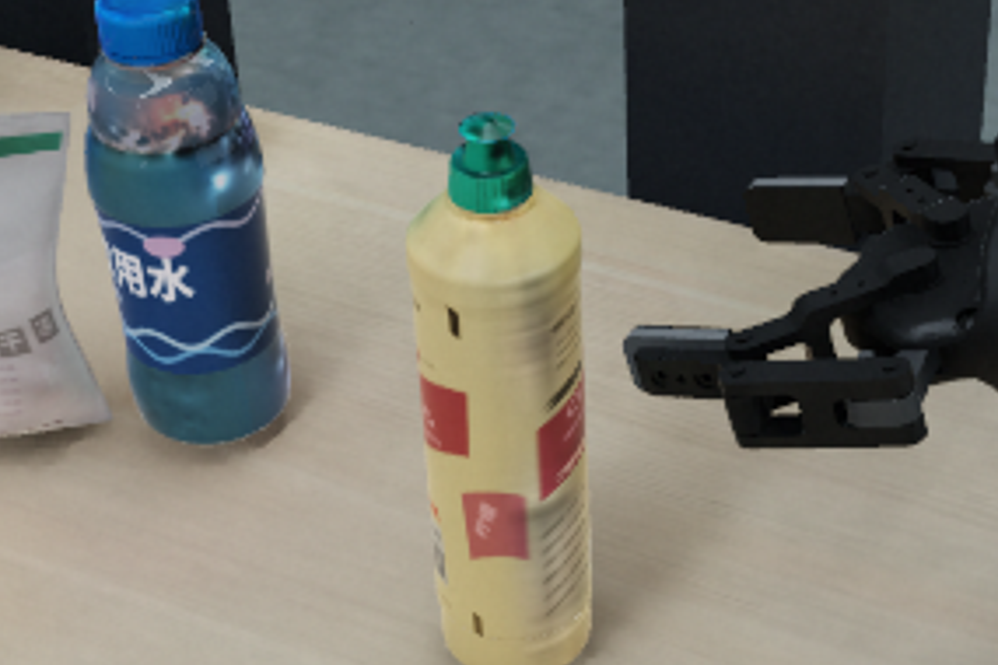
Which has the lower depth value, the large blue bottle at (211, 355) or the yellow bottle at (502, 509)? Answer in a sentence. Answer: Comparing how far the large blue bottle at (211, 355) and the yellow bottle at (502, 509) are from the camera, the nearer is the yellow bottle.
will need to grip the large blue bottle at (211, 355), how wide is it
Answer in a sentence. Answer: The large blue bottle at (211, 355) has a width of 6.7 cm.
